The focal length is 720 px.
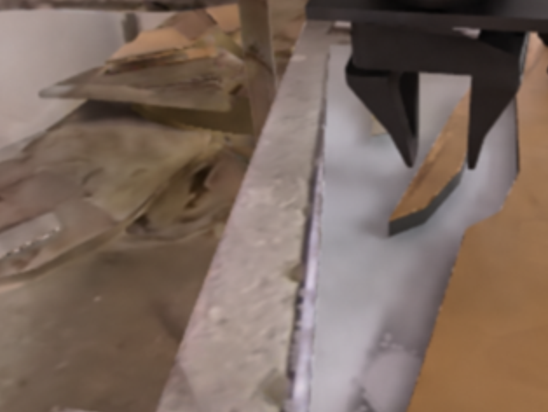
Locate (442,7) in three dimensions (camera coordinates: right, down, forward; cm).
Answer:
(6.6, -7.8, 28.0)

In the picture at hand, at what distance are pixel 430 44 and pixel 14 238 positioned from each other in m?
1.052

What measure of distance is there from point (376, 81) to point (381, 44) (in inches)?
0.63

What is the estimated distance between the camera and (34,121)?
176.7 centimetres

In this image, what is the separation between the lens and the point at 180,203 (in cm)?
130.0

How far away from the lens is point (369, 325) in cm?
29.3

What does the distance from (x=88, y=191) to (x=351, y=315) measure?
1.045m

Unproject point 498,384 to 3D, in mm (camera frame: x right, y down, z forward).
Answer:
(75, 60, 234)

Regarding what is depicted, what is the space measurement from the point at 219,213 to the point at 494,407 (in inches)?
42.90

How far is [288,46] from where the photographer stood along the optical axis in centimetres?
111.6

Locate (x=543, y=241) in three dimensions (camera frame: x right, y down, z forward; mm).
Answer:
(120, 16, 312)

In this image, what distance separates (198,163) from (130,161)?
11.9cm

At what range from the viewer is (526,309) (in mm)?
269

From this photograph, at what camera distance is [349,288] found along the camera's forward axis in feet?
1.035

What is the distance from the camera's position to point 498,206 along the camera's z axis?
0.369 meters

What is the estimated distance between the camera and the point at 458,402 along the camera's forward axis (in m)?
0.228

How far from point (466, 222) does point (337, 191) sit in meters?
0.075

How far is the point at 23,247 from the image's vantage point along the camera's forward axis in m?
1.183
